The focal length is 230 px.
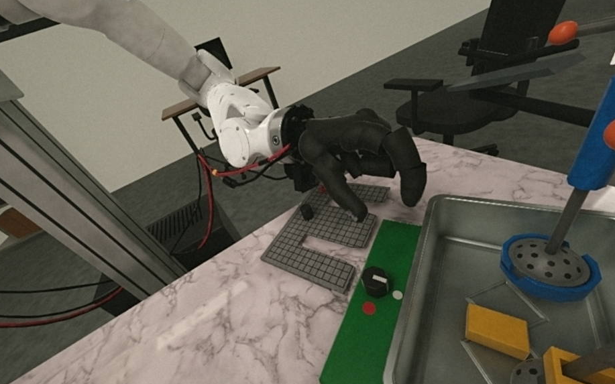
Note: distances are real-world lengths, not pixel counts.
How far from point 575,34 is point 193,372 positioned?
1.589 feet

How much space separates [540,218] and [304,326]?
30.2 cm

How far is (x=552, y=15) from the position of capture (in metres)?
0.934

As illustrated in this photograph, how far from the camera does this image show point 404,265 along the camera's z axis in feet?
1.049

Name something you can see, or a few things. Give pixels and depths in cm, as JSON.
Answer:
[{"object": "grey grid panel", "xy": [310, 261], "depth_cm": 39.0}, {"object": "yellow rectangular block", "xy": [493, 336], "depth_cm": 22.0}, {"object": "perforated dome utensil", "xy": [535, 257], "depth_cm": 22.5}]

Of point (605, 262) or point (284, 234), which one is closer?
point (605, 262)

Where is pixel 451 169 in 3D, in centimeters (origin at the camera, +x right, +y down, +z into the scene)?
(28.9, -4.9, 48.3)

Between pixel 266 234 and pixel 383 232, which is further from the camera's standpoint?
pixel 266 234

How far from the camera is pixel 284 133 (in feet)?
0.938

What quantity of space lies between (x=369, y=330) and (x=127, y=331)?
415 mm

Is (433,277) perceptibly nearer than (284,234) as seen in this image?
Yes

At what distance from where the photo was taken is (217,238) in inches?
27.75

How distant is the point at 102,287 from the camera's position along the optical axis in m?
0.627

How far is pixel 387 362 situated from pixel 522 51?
1.314 metres

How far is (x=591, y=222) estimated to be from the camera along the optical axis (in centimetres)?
23.8

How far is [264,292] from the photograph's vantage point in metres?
0.378

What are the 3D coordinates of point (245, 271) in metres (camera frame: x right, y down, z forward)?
(-0.120, 0.145, 0.422)

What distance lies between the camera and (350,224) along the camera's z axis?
1.404ft
